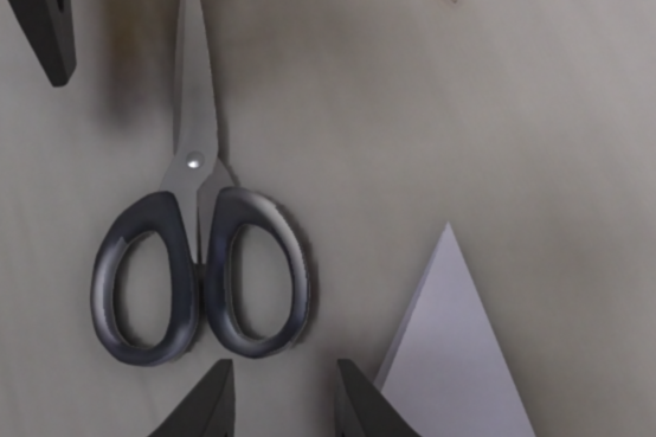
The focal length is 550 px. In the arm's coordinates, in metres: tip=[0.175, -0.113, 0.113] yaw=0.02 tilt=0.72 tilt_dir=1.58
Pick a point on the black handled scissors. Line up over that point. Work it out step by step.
Black handled scissors: at (184, 179)
Spot straight below the gripper: (284, 378)
Gap right in the picture: about -0.031 m
Gap up in the picture: about 0.060 m
Picture right, in the arm's axes = (cos(yaw), sin(yaw)) = (cos(0.02), sin(0.02)) = (1.000, 0.020)
Picture up, in the arm's axes = (-sin(yaw), cos(yaw)) = (-0.020, 1.000)
Move = gap right * picture right + gap up * picture up = -0.031 * (1.000, 0.020) + 0.060 * (-0.020, 1.000) = (-0.032, 0.059) m
New position = tip + move = (0.175, -0.113) + (-0.032, 0.059) = (0.143, -0.054) m
Distance to move = sqrt((-0.032)^2 + 0.059^2) = 0.067 m
Lined up already (within 0.02 m)? 0.067 >= 0.02, so no
